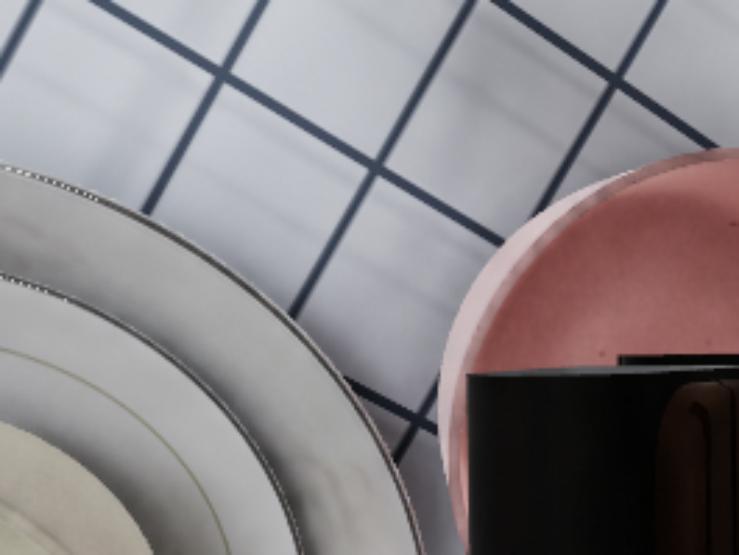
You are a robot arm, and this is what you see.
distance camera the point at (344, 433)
It's about 17.8 cm away.

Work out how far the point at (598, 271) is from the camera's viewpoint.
Approximately 20.6 cm.

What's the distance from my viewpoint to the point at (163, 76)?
It's 20.0 cm away.

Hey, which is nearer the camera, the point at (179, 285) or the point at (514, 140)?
The point at (179, 285) is in front.

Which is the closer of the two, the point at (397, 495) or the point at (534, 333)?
It looks like the point at (397, 495) is nearer.

